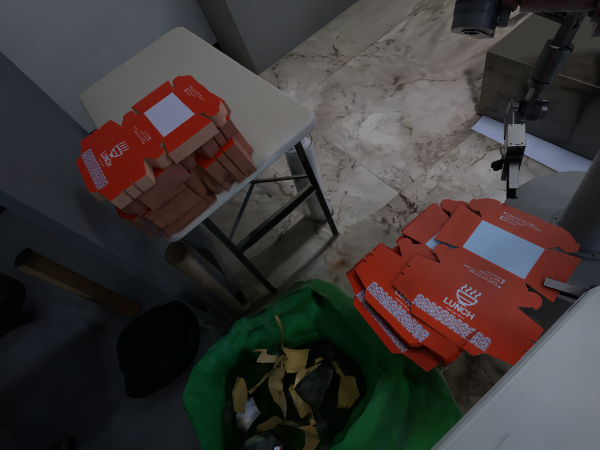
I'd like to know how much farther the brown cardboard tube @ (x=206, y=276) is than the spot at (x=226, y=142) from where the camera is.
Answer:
35.4 cm
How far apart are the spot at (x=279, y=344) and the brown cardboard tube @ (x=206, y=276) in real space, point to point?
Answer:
38.1 cm
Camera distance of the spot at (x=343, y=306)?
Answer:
121.4 cm
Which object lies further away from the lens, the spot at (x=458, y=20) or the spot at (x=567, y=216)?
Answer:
the spot at (x=567, y=216)
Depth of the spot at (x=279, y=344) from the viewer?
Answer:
126.5 cm
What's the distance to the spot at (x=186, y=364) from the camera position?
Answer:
148.7 cm
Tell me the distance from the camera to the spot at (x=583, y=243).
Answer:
107.2 cm
